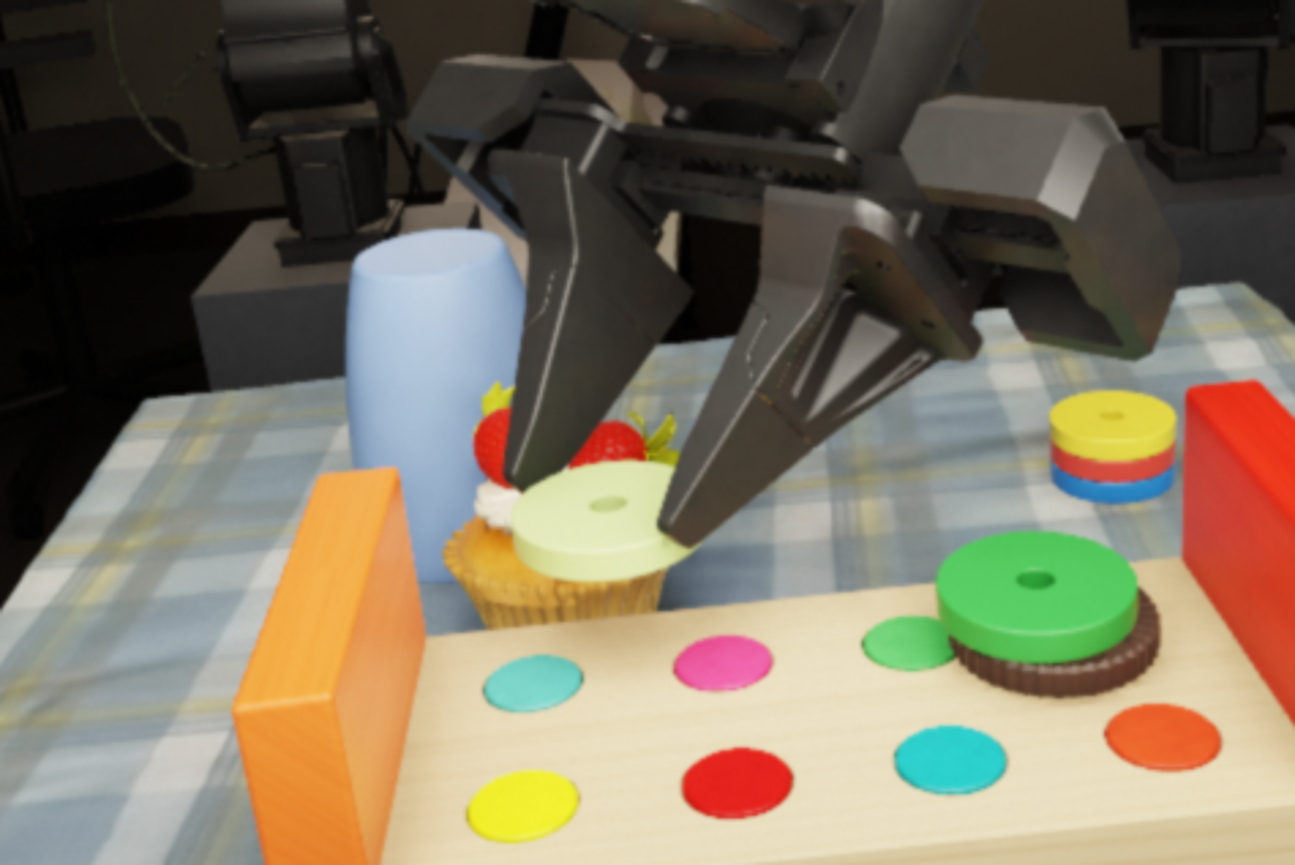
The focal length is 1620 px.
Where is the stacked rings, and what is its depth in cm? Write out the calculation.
Location: (1154, 429)
Opposite edges: (1050, 425), (1175, 425)
Size in the image = 1175 - 1050 = 125 px
True size ≈ 4.1 cm
Depth = focal length · true size / size in the image = 1620 · 4.1 / 125 = 53.1 cm
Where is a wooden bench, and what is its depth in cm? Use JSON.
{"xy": [380, 765], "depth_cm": 31.7}
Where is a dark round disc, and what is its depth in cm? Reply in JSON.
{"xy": [1113, 658], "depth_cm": 33.6}
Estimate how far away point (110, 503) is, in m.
0.630
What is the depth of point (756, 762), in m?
0.327
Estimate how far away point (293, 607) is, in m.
0.313
